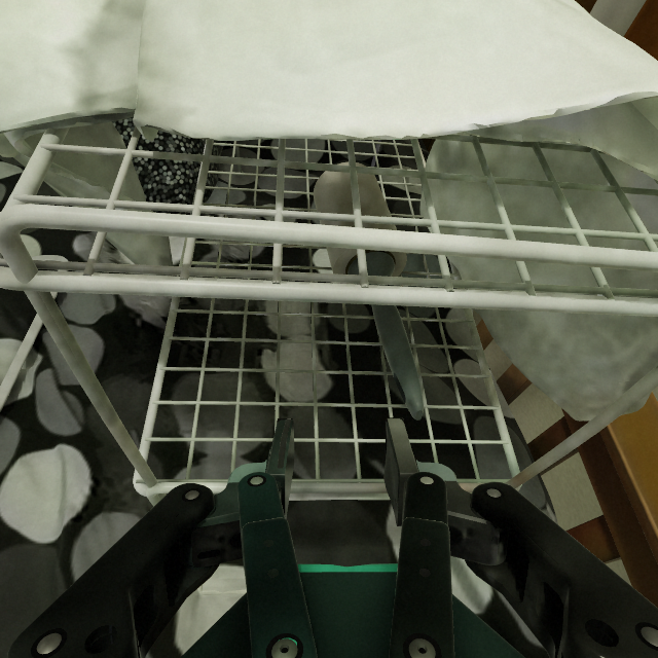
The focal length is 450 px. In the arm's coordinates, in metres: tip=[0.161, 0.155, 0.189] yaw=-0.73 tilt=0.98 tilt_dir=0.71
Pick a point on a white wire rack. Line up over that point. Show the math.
White wire rack: at (346, 484)
Spot straight below the gripper: (275, 566)
Gap right in the image ≈ 0.023 m
Gap up in the image ≈ 0.013 m
Image right, in the arm's axes = (cos(yaw), sin(yaw)) = (cos(-0.73), sin(-0.73)) = (0.745, -0.667)
Image up, in the arm's axes = (-sin(yaw), cos(yaw)) = (0.667, 0.745)
Move = gap right * image right + gap up * image up = 0.023 * (0.745, -0.667) + 0.013 * (0.667, 0.745) = (0.026, -0.006) m
New position = tip + move = (0.161, 0.155) + (0.026, -0.006) = (0.187, 0.149) m
Distance to move = sqrt(0.026^2 + (-0.006)^2) = 0.027 m
Lined up before moving (within 0.02 m)? 0.027 >= 0.02, so no
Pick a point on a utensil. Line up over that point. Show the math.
Utensil: at (404, 355)
Spot straight below the gripper: (275, 566)
Gap right in the image ≈ 0.059 m
Gap up in the image ≈ 0.093 m
Image right, in the arm's axes = (cos(yaw), sin(yaw)) = (cos(-0.73), sin(-0.73)) = (0.745, -0.667)
Image up, in the arm's axes = (-sin(yaw), cos(yaw)) = (0.667, 0.745)
Move = gap right * image right + gap up * image up = 0.059 * (0.745, -0.667) + 0.093 * (0.667, 0.745) = (0.106, 0.030) m
New position = tip + move = (0.161, 0.155) + (0.106, 0.030) = (0.267, 0.185) m
Distance to move = sqrt(0.106^2 + 0.030^2) = 0.110 m
Lined up before moving (within 0.02 m)? 0.110 >= 0.02, so no
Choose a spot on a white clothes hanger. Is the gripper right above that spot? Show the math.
White clothes hanger: at (5, 390)
Spot straight below the gripper: (275, 566)
Gap right in the image ≈ -0.269 m
Gap up in the image ≈ 0.139 m
Image right, in the arm's axes = (cos(yaw), sin(yaw)) = (cos(-0.73), sin(-0.73)) = (0.745, -0.667)
Image up, in the arm's axes = (-sin(yaw), cos(yaw)) = (0.667, 0.745)
Move = gap right * image right + gap up * image up = -0.269 * (0.745, -0.667) + 0.139 * (0.667, 0.745) = (-0.108, 0.283) m
New position = tip + move = (0.161, 0.155) + (-0.108, 0.283) = (0.053, 0.438) m
Distance to move = sqrt((-0.108)^2 + 0.283^2) = 0.303 m
Lined up (within 0.02 m)? 0.303 >= 0.02, so no
